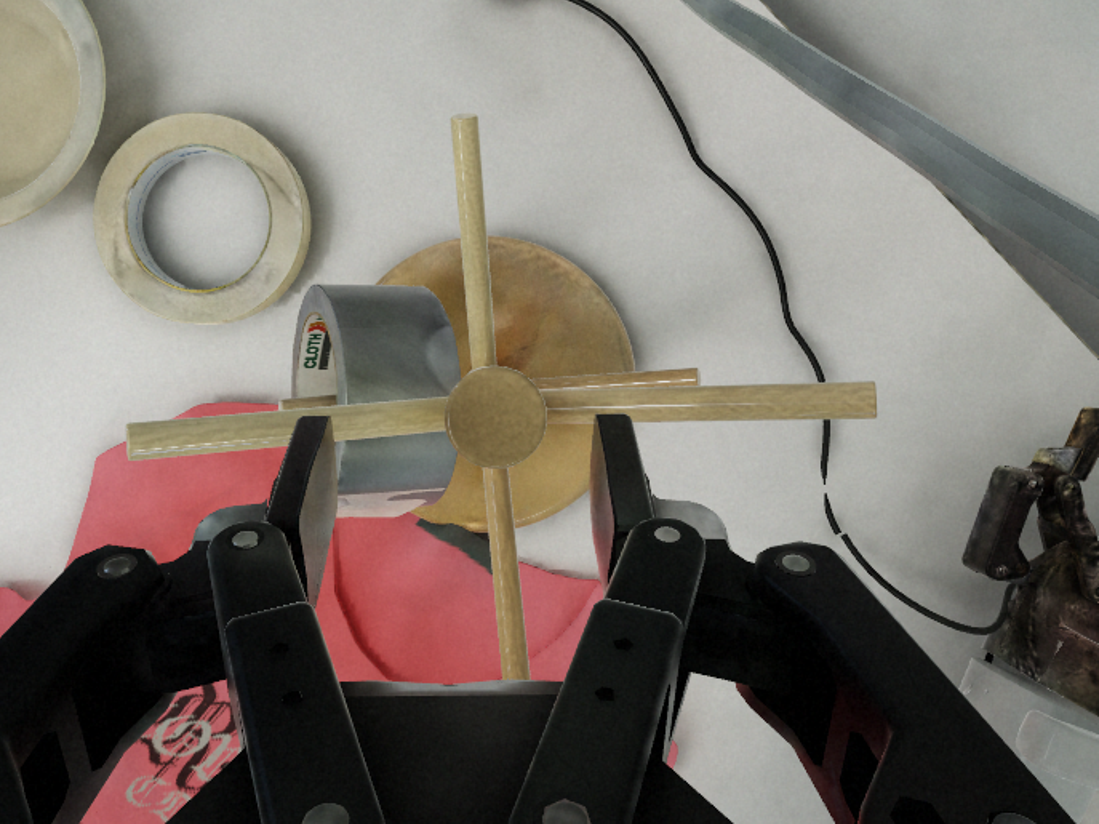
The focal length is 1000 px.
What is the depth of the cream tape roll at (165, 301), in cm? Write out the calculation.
Physical size ≈ 11.9 cm
Opposite edges: (93, 218), (310, 218)
Apparent size = 310 - 93 = 217 px
Distance from the camera = focal length * physical size / apparent size = 1000 * 11.9 / 217 = 54.8 cm
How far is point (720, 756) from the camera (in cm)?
57.5
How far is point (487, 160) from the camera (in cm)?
56.8
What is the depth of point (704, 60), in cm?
56.5
